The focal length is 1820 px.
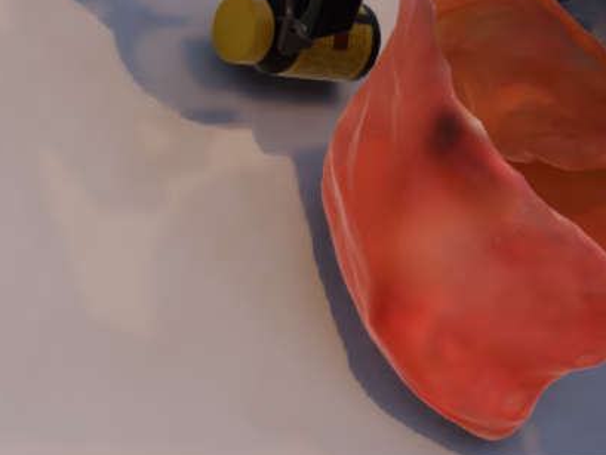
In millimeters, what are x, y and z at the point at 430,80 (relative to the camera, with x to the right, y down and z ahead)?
(66, -76, 951)

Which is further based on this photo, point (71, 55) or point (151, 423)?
point (71, 55)

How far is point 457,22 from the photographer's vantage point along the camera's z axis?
1.099 m

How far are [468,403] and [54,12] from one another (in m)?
0.328

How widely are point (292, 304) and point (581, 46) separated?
0.226 m

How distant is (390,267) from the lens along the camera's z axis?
96.4 cm

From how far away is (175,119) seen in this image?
41.54 inches

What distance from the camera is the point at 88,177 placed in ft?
3.216

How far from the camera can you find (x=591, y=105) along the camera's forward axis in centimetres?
107.7

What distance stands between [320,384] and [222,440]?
0.088 metres

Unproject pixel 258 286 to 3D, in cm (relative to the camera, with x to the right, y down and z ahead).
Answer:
(-2.4, 3.3, 100.3)

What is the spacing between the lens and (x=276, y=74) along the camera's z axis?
44.07 inches

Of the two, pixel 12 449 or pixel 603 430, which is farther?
pixel 603 430

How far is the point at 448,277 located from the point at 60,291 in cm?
20.3

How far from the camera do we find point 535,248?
94.6 centimetres

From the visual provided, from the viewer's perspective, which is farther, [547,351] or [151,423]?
[547,351]

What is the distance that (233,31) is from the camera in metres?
1.096
